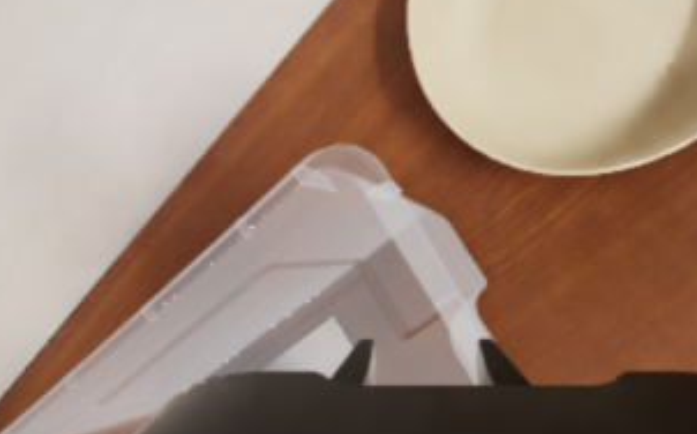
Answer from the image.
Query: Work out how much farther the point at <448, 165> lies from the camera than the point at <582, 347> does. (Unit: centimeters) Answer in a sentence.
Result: How much farther the point at <448, 165> is than the point at <582, 347> from the camera: 5.3 centimeters.
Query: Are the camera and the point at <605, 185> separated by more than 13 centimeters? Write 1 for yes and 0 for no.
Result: 1
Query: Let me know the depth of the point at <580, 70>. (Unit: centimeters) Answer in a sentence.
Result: The point at <580, 70> has a depth from the camera of 27.0 centimeters.
